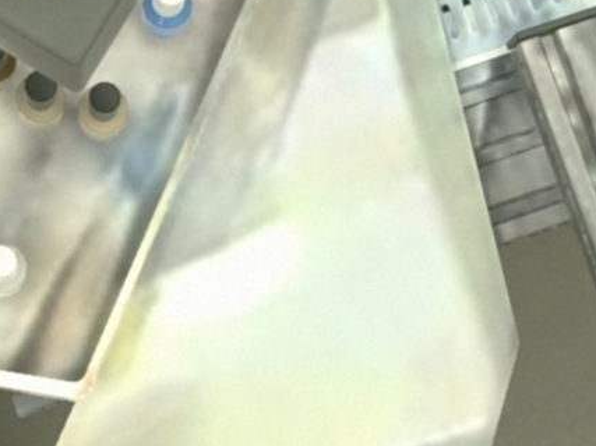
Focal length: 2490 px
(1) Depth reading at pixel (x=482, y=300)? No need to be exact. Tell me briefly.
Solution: Roughly 1.2m from the viewpoint.
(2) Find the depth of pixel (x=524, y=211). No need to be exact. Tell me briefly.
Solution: Close to 1.2m.
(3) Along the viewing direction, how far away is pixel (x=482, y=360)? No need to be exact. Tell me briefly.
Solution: Approximately 1.2m.
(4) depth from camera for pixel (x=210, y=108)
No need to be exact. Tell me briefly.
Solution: Looks like 1.2m.
